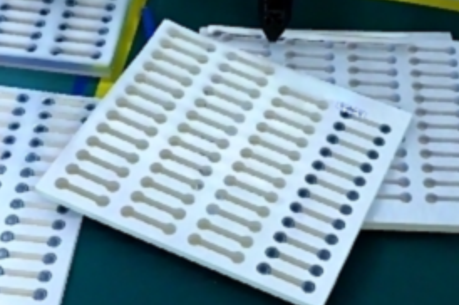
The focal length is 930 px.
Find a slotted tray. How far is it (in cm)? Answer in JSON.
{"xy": [109, 170], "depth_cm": 74.5}
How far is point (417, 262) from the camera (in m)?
0.754
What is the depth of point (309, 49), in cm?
86.3
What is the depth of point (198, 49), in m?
0.837
